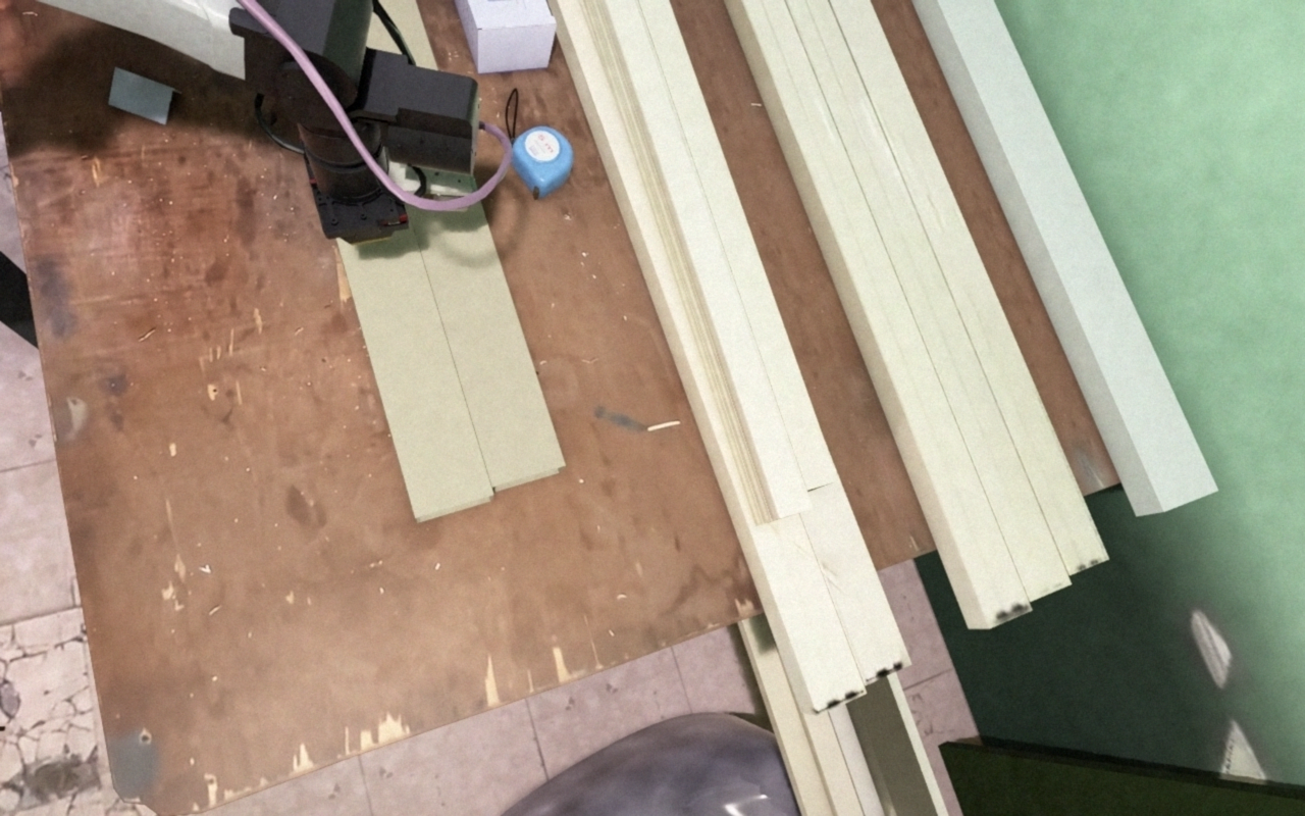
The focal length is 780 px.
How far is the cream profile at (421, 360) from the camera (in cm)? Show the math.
Physical span: about 7.6 cm
Edges: (374, 374), (450, 352)
Span in the image = sqrt((450 - 374)^2 + (374 - 352)^2) = 79 px
Depth = focal length * physical span / span in the image = 780 * 7.6 / 79 = 75.0 cm
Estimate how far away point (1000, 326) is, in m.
0.979
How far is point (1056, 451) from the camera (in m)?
0.949
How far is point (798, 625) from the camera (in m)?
0.801
